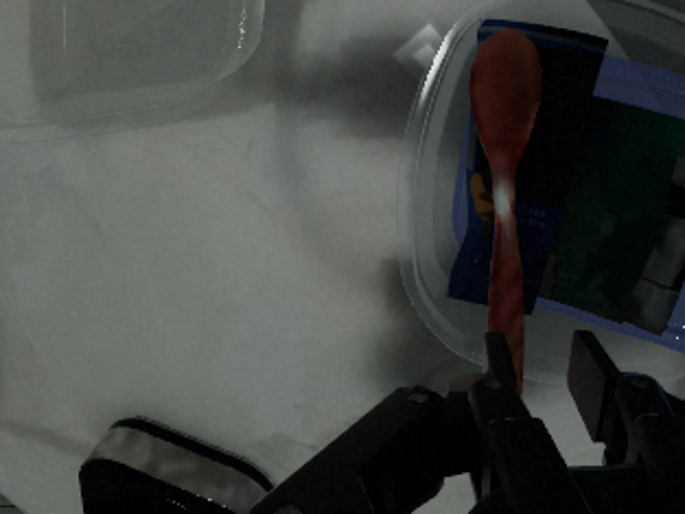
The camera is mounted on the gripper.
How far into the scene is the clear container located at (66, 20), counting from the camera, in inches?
9.2 in from the camera.
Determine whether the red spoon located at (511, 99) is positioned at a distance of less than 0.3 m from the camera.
yes
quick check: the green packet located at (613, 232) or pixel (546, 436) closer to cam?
Pixel (546, 436) is closer to the camera.
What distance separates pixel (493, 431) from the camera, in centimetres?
9.0 cm, roughly.
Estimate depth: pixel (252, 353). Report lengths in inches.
About 11.3 in.
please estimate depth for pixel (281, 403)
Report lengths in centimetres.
It's 29.7 cm away.
